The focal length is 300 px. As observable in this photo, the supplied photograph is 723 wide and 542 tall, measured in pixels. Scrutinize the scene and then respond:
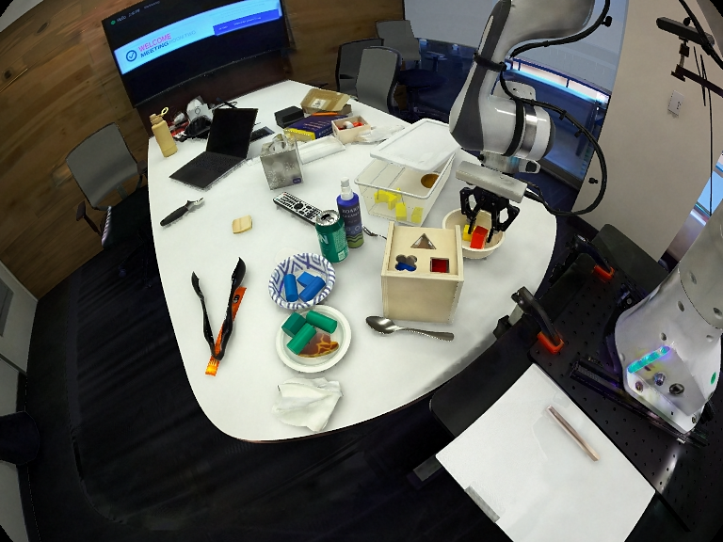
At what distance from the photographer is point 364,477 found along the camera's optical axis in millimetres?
1003

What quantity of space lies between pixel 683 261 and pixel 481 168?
383mm

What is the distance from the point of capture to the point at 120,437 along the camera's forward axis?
1094 mm

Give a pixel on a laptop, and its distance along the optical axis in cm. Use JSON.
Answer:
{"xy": [239, 125], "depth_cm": 113.7}

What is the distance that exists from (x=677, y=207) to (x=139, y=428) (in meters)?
3.124

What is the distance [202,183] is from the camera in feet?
3.471

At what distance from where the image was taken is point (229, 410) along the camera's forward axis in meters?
0.506

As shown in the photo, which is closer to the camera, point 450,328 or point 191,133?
point 450,328

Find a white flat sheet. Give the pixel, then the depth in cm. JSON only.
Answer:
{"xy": [542, 480], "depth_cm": 26.1}

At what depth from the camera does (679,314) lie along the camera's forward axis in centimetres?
21.0

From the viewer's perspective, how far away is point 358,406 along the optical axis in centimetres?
50.2

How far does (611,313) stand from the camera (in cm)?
38.8

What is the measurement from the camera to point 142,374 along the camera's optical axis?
53.03 inches

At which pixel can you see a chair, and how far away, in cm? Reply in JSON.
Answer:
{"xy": [132, 221], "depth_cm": 153.2}

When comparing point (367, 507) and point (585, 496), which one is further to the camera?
point (367, 507)

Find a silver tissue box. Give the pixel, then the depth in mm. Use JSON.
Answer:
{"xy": [276, 166], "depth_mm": 906}

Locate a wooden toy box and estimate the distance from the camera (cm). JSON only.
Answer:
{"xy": [419, 286], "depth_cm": 51.2}

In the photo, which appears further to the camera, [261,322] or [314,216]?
[314,216]

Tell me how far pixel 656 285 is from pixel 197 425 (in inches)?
67.90

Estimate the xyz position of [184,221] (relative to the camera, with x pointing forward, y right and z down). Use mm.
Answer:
(923, -611, -171)

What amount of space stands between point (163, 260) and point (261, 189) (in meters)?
0.406

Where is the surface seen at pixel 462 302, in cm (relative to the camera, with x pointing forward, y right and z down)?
(62.0, 21.5, 6.7)
